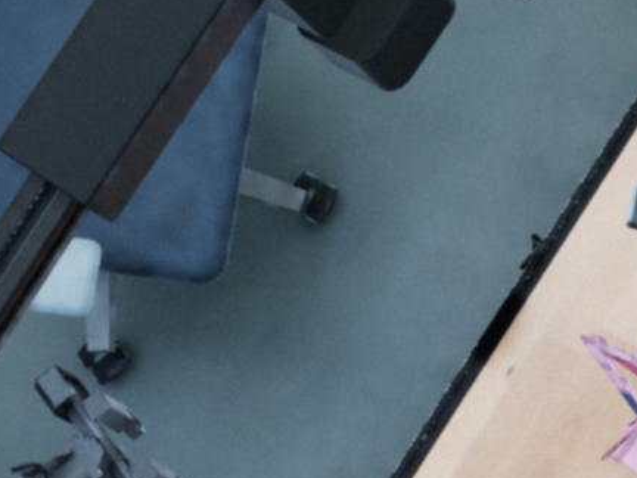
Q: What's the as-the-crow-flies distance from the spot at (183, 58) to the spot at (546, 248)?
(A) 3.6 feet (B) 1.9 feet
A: (A)
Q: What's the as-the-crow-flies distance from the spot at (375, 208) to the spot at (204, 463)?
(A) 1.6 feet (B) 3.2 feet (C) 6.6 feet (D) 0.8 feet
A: (A)
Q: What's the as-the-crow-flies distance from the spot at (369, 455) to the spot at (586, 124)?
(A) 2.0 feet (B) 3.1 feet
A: (A)
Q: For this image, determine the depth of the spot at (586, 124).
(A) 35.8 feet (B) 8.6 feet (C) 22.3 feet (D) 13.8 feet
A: (B)
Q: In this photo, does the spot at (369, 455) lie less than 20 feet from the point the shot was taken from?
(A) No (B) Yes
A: (B)
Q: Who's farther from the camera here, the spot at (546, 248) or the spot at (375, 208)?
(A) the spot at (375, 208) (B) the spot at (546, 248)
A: (A)
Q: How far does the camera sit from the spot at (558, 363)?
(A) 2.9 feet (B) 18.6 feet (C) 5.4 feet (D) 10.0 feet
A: (C)
